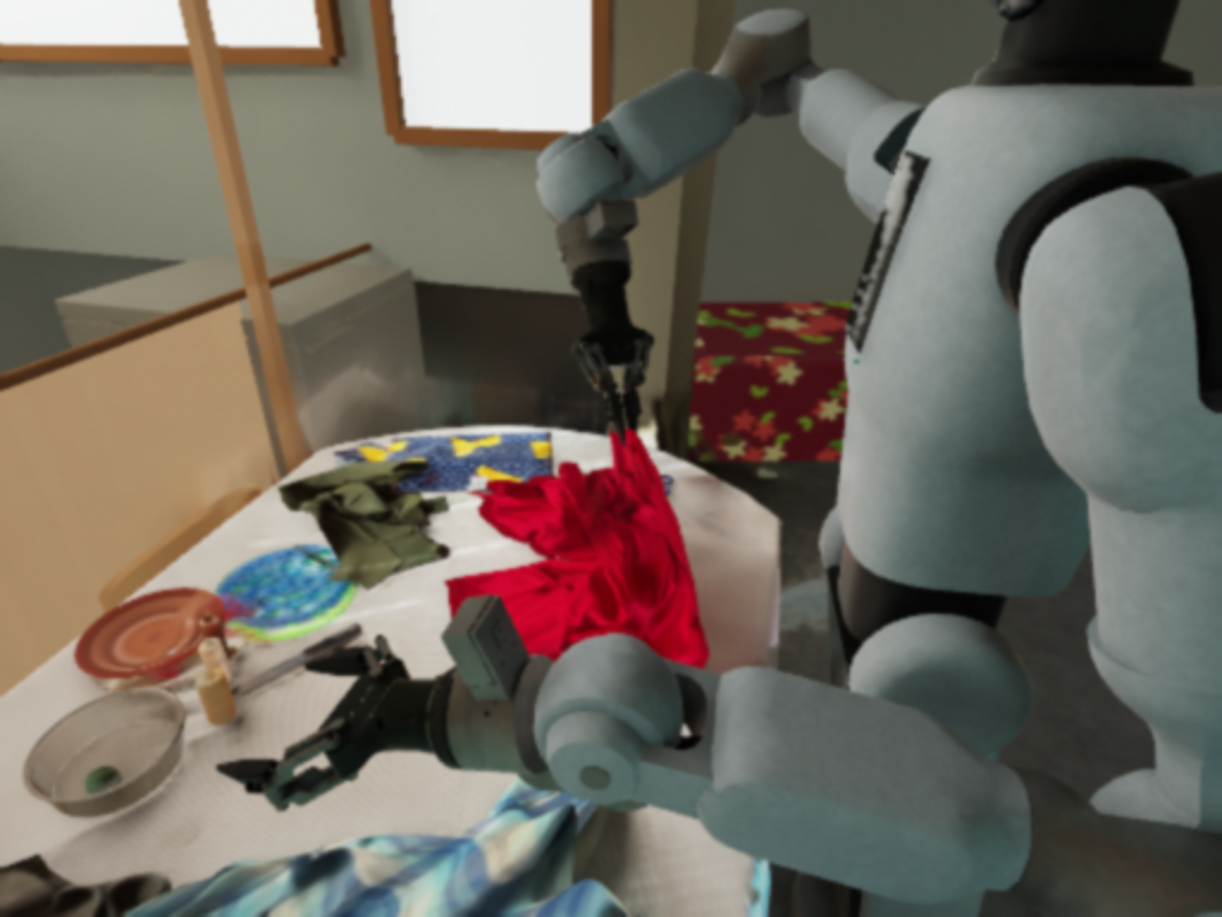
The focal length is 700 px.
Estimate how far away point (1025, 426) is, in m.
0.472
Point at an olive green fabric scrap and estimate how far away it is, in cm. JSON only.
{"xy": [361, 533], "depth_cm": 94.6}
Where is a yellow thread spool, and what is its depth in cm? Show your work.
Pixel: (215, 703)
Opposite edges: (207, 671), (224, 723)
Size in pixels = √((224 − 207)² + (723 − 671)²) = 55 px
Physical size ≈ 5.4 cm
Distance = focal length × physical size / size in pixels = 700 × 5.4 / 55 = 68.7 cm
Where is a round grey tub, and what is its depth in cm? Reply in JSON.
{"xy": [134, 734], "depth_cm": 67.8}
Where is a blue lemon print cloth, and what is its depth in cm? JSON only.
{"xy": [511, 459], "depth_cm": 116.3}
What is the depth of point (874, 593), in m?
0.632
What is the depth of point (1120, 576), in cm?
35.5
